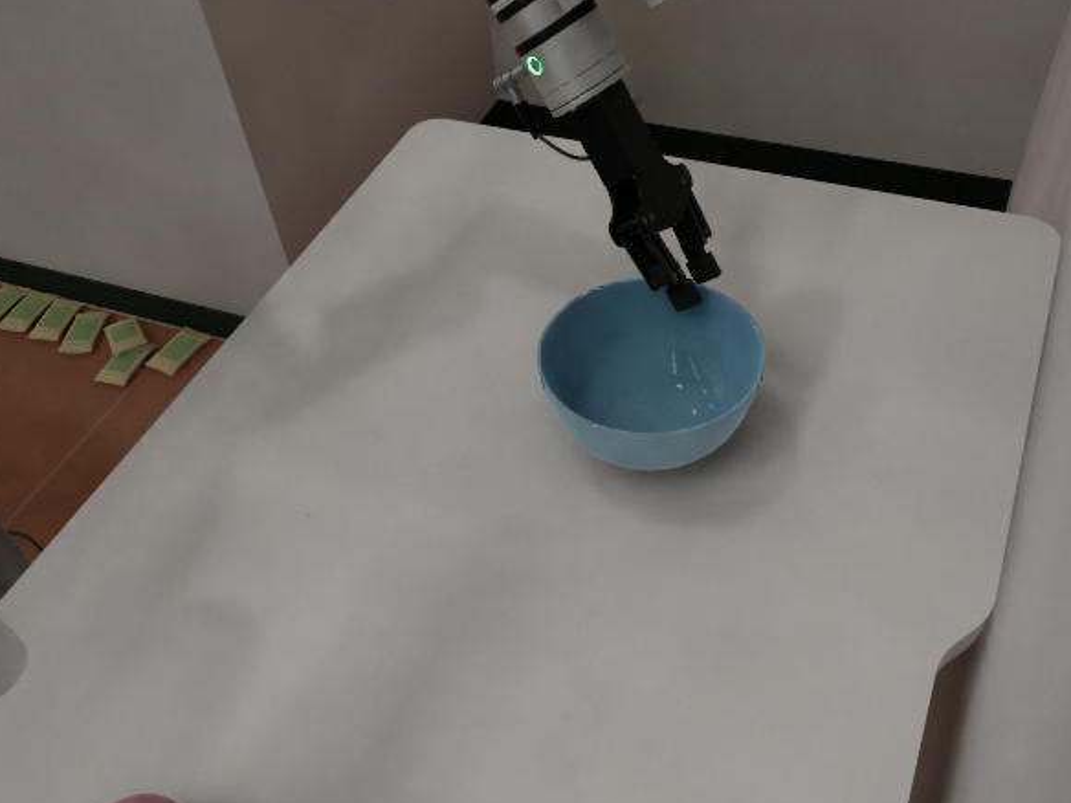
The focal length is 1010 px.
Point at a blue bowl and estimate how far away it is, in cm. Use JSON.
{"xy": [681, 400], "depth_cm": 73.2}
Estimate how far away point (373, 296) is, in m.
0.842
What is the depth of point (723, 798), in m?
0.551
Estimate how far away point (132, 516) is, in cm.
71.2
